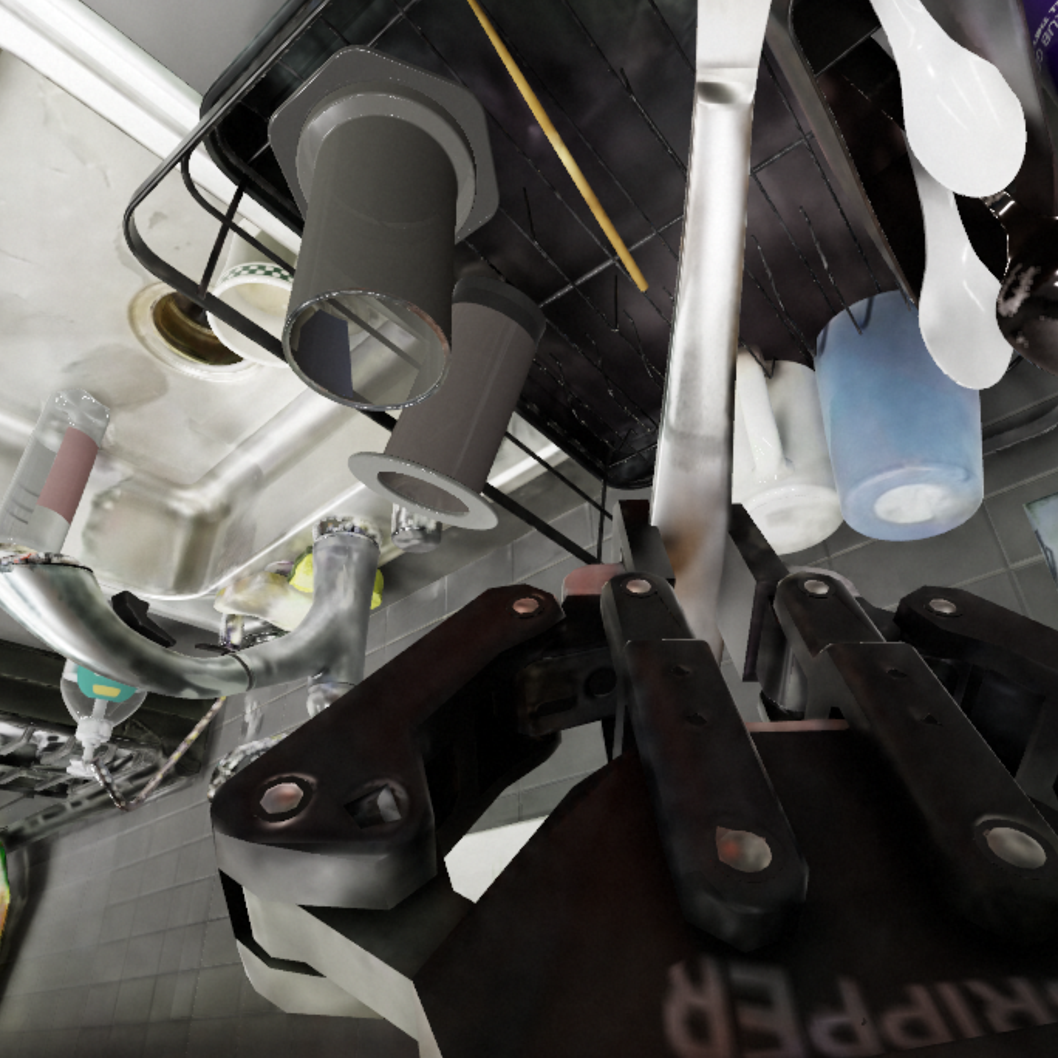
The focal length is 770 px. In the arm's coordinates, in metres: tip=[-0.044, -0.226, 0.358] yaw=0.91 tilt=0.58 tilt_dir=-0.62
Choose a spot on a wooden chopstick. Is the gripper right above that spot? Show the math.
Wooden chopstick: at (525, 85)
Going straight down, the gripper lands: above the image
Offset right in the image ~ -0.026 m
Offset up in the image ~ -0.047 m
Image right, in the arm's axes = (cos(yaw), sin(yaw)) = (cos(0.91), sin(0.91)) = (0.614, 0.790)
Image up, in the arm's axes = (-sin(yaw), cos(yaw)) = (-0.790, 0.614)
Move = offset right * image right + offset up * image up = -0.026 * (0.614, 0.790) + (-0.047) * (-0.790, 0.614) = (0.021, -0.049) m
Goal = tip + move = (-0.044, -0.226) + (0.021, -0.049) = (-0.023, -0.275) m
Length of the move = sqrt(0.021**2 + (-0.049)**2) = 0.053 m
Lined up (within 0.02 m)? 0.053 >= 0.02, so no
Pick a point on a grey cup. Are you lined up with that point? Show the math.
Grey cup: at (375, 204)
Going straight down, the gripper lands: above the image
Offset right in the image ~ -0.085 m
Offset up in the image ~ -0.043 m
Image right, in the arm's axes = (cos(yaw), sin(yaw)) = (cos(0.91), sin(0.91)) = (0.614, 0.790)
Image up, in the arm's axes = (-sin(yaw), cos(yaw)) = (-0.790, 0.614)
Move = offset right * image right + offset up * image up = -0.085 * (0.614, 0.790) + (-0.043) * (-0.790, 0.614) = (-0.018, -0.094) m
Goal = tip + move = (-0.044, -0.226) + (-0.018, -0.094) = (-0.062, -0.320) m
Length of the move = sqrt((-0.018)**2 + (-0.094)**2) = 0.096 m
Lined up (within 0.02 m)? 0.096 >= 0.02, so no
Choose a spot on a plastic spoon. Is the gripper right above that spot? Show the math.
Plastic spoon: at (947, 303)
Going straight down, the gripper lands: above the image
Offset right in the image ~ 0.141 m
Offset up in the image ~ -0.065 m
Image right, in the arm's axes = (cos(yaw), sin(yaw)) = (cos(0.91), sin(0.91)) = (0.614, 0.790)
Image up, in the arm's axes = (-sin(yaw), cos(yaw)) = (-0.790, 0.614)
Move = offset right * image right + offset up * image up = 0.141 * (0.614, 0.790) + (-0.065) * (-0.790, 0.614) = (0.138, 0.071) m
Goal = tip + move = (-0.044, -0.226) + (0.138, 0.071) = (0.094, -0.155) m
Length of the move = sqrt(0.138**2 + 0.071**2) = 0.155 m
Lined up (within 0.02 m)? 0.155 >= 0.02, so no
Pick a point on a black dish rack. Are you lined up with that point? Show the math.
Black dish rack: at (203, 294)
Going straight down, the gripper lands: above the image
Offset right in the image ~ -0.168 m
Offset up in the image ~ -0.090 m
Image right, in the arm's axes = (cos(yaw), sin(yaw)) = (cos(0.91), sin(0.91)) = (0.614, 0.790)
Image up, in the arm's axes = (-sin(yaw), cos(yaw)) = (-0.790, 0.614)
Move = offset right * image right + offset up * image up = -0.168 * (0.614, 0.790) + (-0.090) * (-0.790, 0.614) = (-0.032, -0.188) m
Goal = tip + move = (-0.044, -0.226) + (-0.032, -0.188) = (-0.076, -0.414) m
Length of the move = sqrt((-0.032)**2 + (-0.188)**2) = 0.191 m
Lined up (within 0.02 m)? 0.191 >= 0.02, so no
